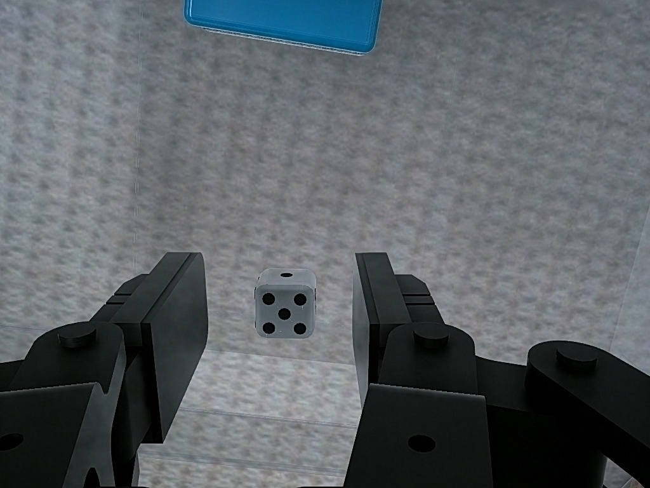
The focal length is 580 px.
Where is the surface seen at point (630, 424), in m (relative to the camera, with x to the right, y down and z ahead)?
(0.033, 0.020, 0.064)

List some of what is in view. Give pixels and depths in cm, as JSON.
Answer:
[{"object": "white die", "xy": [287, 318], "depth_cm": 14.6}]

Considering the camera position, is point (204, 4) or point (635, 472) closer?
point (635, 472)

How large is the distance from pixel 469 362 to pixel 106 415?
0.04 meters

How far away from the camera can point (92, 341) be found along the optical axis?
0.268ft

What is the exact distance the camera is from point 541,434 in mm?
75

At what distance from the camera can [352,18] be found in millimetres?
120

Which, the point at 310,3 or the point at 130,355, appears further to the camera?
the point at 310,3

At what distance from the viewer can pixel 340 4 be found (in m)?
0.12

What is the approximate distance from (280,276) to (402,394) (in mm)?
92

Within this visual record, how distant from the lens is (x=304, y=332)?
0.481 feet

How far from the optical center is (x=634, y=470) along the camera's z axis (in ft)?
0.20

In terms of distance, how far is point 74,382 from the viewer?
72 millimetres

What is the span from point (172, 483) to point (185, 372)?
17.9 cm

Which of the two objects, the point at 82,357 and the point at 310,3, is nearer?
the point at 82,357

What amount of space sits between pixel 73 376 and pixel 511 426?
56 mm

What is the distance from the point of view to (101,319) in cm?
10.0

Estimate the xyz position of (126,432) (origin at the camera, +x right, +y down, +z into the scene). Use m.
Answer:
(-0.029, 0.027, 0.085)
